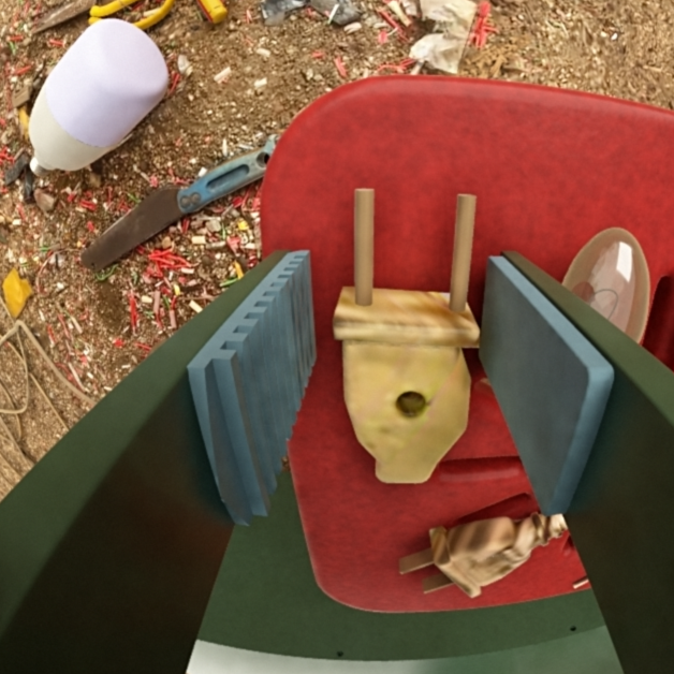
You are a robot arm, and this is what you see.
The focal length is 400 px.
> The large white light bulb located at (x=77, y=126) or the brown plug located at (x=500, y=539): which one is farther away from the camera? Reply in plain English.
The farther one is the large white light bulb.
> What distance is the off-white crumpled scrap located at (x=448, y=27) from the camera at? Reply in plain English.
Around 24.2 cm.
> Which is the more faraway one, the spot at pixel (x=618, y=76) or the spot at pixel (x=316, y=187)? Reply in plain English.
Farther: the spot at pixel (x=618, y=76)
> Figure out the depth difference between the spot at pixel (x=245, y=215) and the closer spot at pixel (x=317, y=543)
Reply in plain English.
20.9 cm farther.
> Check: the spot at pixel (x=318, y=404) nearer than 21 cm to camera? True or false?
true
